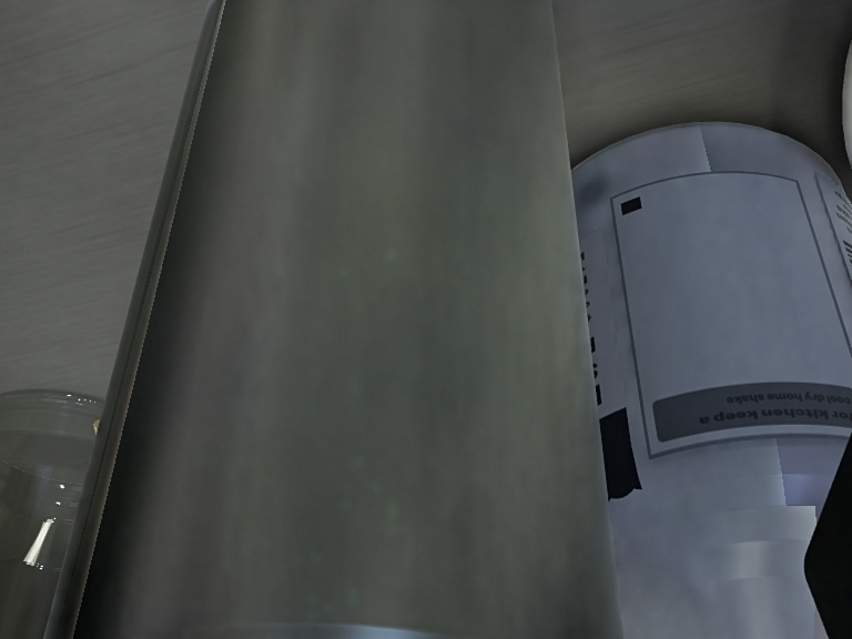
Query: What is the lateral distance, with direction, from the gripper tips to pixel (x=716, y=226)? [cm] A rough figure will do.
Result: right 8 centimetres
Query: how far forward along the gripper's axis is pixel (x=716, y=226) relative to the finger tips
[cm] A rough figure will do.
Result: 13 centimetres
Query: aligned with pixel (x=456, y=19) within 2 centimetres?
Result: no
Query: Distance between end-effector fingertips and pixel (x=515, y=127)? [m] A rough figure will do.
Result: 0.03 metres
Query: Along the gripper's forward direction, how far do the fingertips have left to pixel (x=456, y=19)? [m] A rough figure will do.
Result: 0.03 metres
